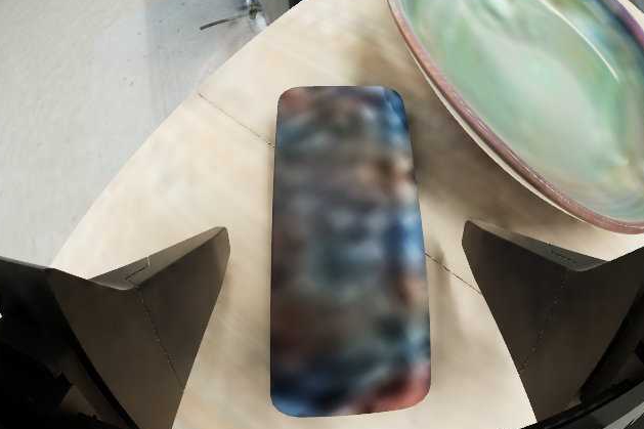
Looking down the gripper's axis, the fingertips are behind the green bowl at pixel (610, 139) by 34 millimetres.
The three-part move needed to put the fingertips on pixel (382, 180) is 12 millimetres right, 19 millimetres up and 10 millimetres forward.
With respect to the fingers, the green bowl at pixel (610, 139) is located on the right.
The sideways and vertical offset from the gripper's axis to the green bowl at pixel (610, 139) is 161 millimetres right and 38 millimetres up.
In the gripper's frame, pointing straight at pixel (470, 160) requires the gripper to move up.
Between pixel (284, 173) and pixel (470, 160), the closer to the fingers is pixel (284, 173).
